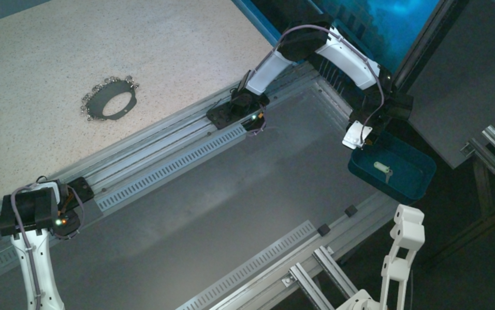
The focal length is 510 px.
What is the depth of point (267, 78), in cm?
140.3
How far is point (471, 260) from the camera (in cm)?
230.1
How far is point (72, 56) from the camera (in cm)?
161.5
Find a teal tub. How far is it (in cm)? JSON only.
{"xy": [407, 178], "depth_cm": 155.8}
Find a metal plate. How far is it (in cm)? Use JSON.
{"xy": [123, 86], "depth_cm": 158.1}
